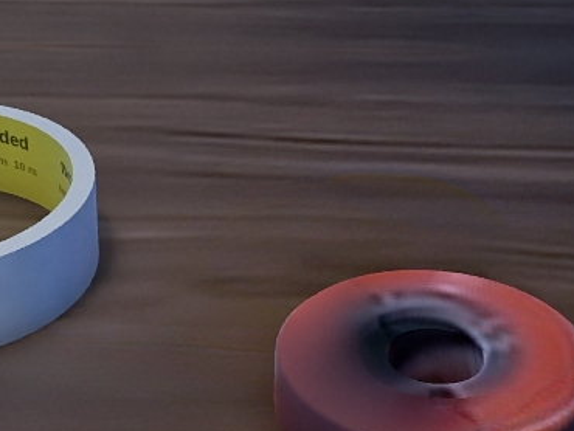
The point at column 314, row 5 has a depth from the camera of 52.8 centimeters.
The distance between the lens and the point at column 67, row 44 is 49.2 centimeters.
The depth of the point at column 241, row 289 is 35.6 centimeters.
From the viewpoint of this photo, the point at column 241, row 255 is 37.1 centimeters away.
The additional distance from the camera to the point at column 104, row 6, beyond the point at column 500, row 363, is 21.7 centimeters.
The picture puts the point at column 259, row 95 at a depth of 45.8 centimeters.
